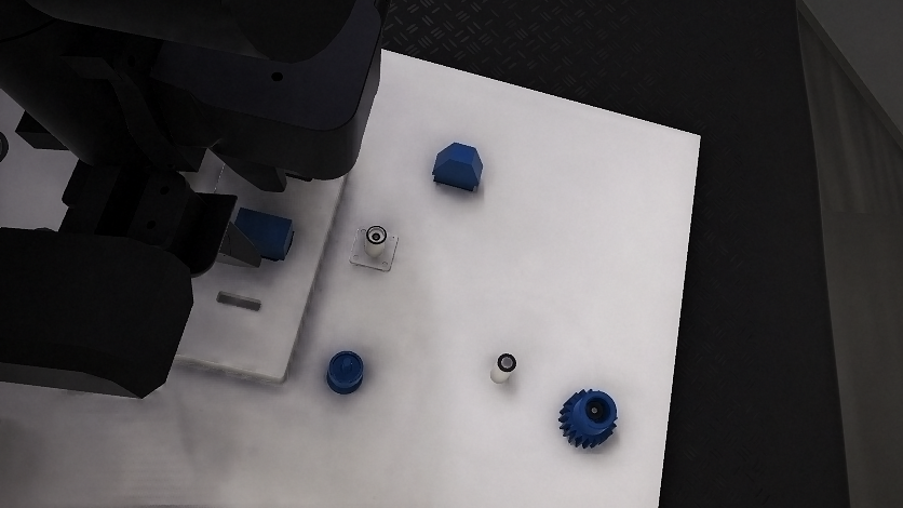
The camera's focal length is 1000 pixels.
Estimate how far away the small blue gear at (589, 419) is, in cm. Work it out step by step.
Real span ~ 2.2 cm
Endpoints: (568, 398), (607, 437)
Span in pixels = sqrt((607 - 568)**2 + (437 - 398)**2) = 55 px
Depth = focal length * real span / span in pixels = 1000 * 2.2 / 55 = 40.0 cm
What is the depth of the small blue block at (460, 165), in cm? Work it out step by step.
Real span ~ 2.0 cm
Endpoints: (436, 159), (481, 171)
Span in pixels = sqrt((481 - 436)**2 + (171 - 159)**2) = 47 px
Depth = focal length * real span / span in pixels = 1000 * 2.0 / 47 = 42.6 cm
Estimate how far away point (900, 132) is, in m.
1.435
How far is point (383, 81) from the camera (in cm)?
46.7
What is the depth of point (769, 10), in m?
0.549
